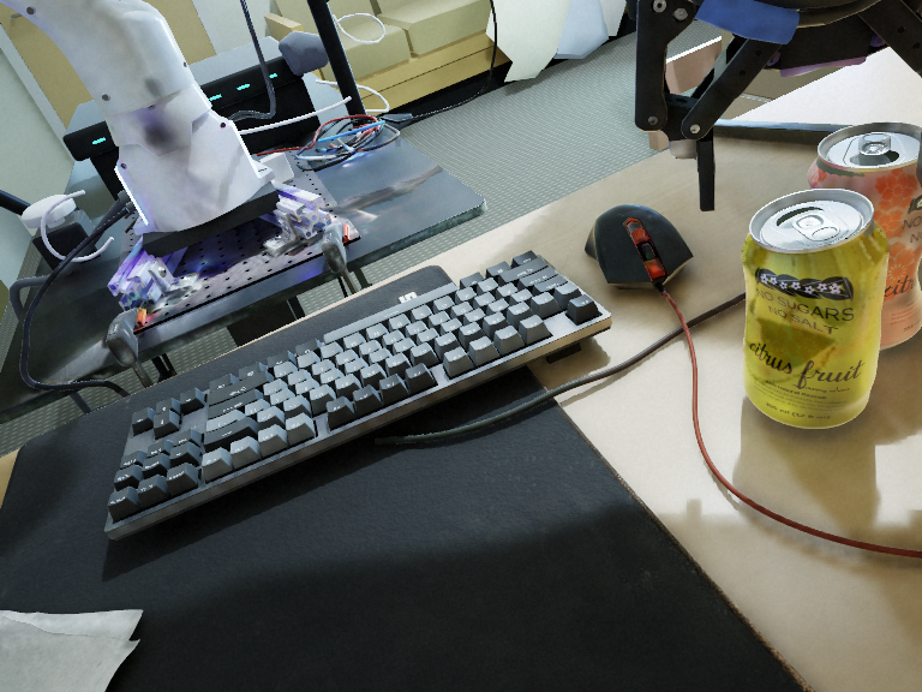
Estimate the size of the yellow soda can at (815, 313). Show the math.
Real size ≈ 12.6 cm
Edge pixels: (815, 189), (815, 428)
Apparent size = 428 − 189 = 239 px
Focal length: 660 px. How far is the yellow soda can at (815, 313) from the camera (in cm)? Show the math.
Depth = focal length × real size ÷ apparent size = 660 × 12.6 ÷ 239 = 34.8 cm
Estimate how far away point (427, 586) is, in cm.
35.3
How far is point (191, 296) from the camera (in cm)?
79.0
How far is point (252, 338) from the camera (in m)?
0.846
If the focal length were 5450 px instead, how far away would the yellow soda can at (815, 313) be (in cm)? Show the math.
Depth = focal length × real size ÷ apparent size = 5450 × 12.6 ÷ 239 = 287.3 cm
